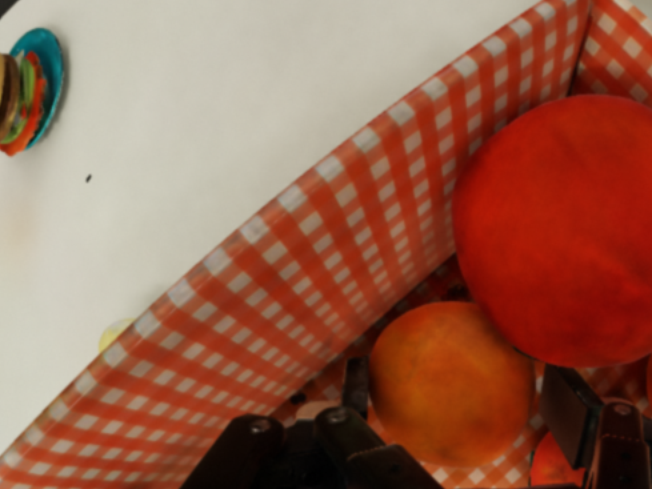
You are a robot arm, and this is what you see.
distance from camera to the toy hamburger near (3, 112): 296 mm.
range to the point at (398, 45): 223 mm.
farther from lens, the point at (360, 471) or the point at (448, 371): The point at (448, 371).
the point at (448, 371) to the toy hamburger near (3, 112) dist: 338 mm.
